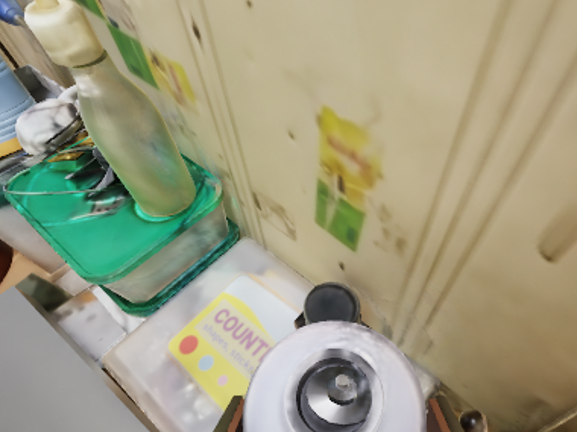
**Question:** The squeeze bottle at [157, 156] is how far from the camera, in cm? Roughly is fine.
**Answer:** 30 centimetres

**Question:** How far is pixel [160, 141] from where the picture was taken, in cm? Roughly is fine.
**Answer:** 30 centimetres

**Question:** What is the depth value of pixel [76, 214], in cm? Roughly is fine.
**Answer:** 37 centimetres

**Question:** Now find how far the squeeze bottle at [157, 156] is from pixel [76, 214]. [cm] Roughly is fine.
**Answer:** 12 centimetres

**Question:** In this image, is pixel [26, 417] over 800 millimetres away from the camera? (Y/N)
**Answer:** N

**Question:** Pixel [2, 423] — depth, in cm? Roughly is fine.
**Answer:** 33 centimetres

